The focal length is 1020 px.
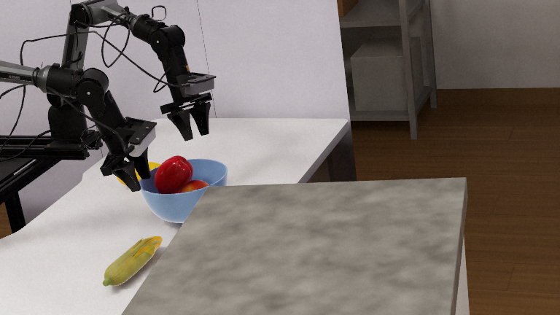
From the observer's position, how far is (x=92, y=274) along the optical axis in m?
2.077

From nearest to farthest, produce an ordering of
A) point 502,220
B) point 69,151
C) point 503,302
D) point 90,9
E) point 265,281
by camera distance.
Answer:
1. point 265,281
2. point 90,9
3. point 69,151
4. point 503,302
5. point 502,220

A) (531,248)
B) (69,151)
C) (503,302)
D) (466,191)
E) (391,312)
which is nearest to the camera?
(391,312)

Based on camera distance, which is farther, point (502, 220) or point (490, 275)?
point (502, 220)

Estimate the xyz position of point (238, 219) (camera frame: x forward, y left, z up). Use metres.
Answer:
(1.514, 0.061, -0.093)

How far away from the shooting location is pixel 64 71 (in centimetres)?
202.1

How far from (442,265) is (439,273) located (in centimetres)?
2.1

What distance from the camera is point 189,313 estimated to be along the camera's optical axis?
1.272 m

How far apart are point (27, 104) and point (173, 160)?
1.037 meters

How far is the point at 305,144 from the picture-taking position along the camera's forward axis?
2619 mm

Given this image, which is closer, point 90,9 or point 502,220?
point 90,9

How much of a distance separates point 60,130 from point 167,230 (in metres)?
0.610

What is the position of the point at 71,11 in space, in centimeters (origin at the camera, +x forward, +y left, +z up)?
(246.8, 50.3, 35.4)

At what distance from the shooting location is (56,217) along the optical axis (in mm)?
2379

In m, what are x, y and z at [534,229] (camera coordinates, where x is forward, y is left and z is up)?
(3.654, -0.910, -0.257)

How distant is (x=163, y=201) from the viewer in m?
2.171

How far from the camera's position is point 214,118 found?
2.908 m

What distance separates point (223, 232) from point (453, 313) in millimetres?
392

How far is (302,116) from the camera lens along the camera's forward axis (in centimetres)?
280.5

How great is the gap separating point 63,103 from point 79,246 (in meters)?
0.552

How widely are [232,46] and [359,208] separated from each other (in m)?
1.380

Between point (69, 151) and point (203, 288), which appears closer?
point (203, 288)

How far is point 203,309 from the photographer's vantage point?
1.276m
